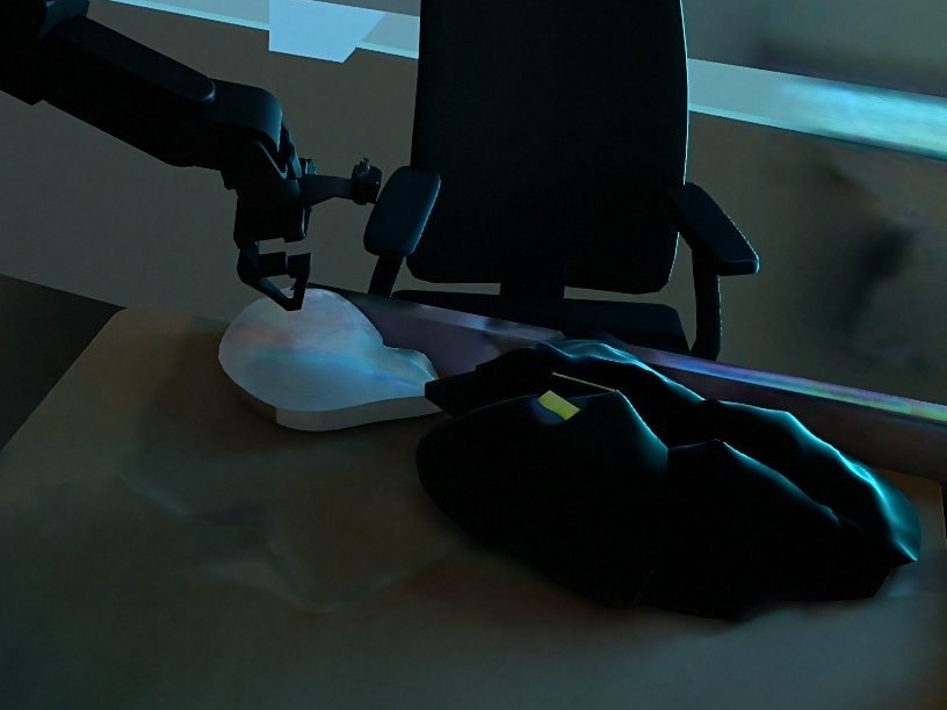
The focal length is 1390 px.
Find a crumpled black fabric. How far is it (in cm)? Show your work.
Position in the image: (583, 514)
Opposite edges: (455, 417), (669, 530)
Size in pixels = sqrt((669 - 455)^2 + (530 - 417)^2) = 242 px
True size: about 21.8 cm
Distance from the camera = focal length * true size / size in pixels = 1390 * 21.8 / 242 = 125.2 cm
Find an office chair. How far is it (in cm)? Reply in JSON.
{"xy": [558, 202], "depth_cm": 194.8}
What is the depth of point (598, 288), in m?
2.011
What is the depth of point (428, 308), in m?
1.515
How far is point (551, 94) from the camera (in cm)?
190.8
